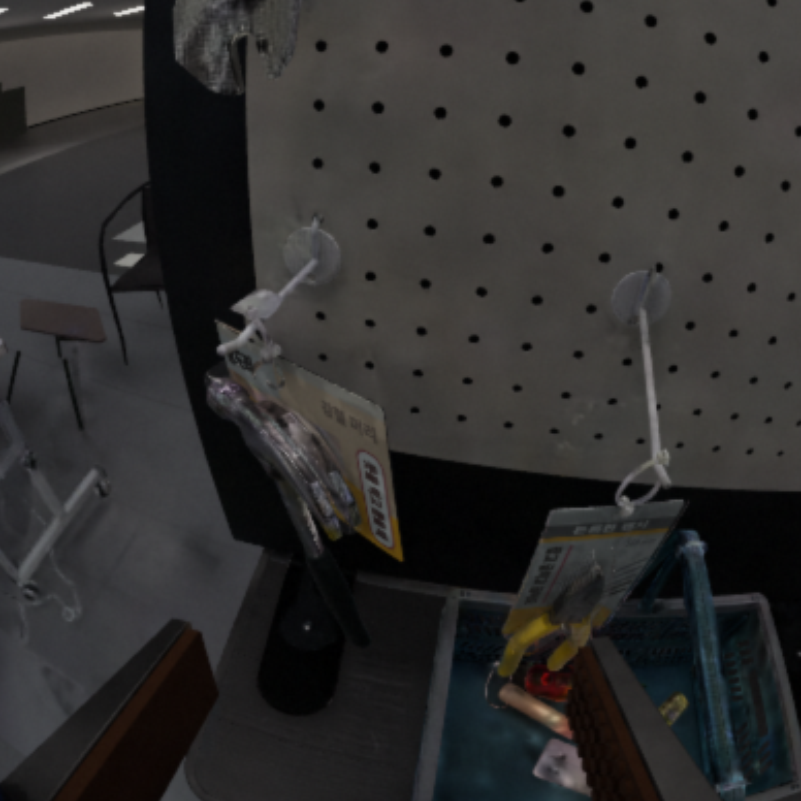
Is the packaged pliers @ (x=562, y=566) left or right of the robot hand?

Right, that's it.

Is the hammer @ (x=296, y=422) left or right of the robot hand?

Left, that's it.

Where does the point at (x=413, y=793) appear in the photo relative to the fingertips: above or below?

The point at (x=413, y=793) appears below the fingertips in the photo.

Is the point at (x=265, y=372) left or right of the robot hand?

Left, that's it.

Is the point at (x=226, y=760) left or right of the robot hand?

Left, that's it.

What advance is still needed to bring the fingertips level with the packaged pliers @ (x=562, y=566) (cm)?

About 12.9 centimeters.

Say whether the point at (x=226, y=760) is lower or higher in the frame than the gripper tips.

In the frame, the point at (x=226, y=760) appears lower than the gripper tips.

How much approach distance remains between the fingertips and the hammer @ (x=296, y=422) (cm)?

Around 11.8 centimeters to go.

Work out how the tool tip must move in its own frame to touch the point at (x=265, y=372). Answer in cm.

Go 7.3 centimeters to the left, 4.6 centimeters up and 13.6 centimeters forward.

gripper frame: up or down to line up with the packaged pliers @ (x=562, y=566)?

You'd move down.

